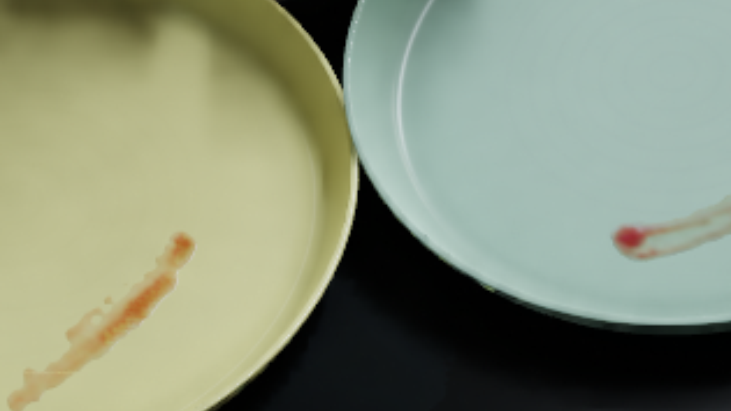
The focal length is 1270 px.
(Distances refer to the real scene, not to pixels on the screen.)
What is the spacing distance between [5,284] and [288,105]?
95 millimetres

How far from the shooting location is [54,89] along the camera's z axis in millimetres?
380

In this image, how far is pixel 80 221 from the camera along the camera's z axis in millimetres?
352

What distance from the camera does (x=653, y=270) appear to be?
32.4cm

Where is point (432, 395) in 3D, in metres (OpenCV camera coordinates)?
(0.017, 0.047, 0.313)

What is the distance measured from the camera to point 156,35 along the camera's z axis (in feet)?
1.296

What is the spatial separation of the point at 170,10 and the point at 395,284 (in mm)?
121

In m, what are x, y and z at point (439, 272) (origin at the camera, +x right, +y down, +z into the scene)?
(0.020, 0.018, 0.342)

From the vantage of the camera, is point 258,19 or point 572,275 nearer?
point 572,275

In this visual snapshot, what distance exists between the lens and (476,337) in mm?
324

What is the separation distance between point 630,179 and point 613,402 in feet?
0.221

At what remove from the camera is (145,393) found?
12.69 inches

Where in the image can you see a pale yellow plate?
[96, 289]

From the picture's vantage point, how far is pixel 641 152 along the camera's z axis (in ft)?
1.131

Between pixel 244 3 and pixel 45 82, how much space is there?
63mm

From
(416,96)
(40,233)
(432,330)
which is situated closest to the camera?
(432,330)

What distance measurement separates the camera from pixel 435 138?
1.197 ft

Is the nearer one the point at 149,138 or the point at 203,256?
the point at 203,256
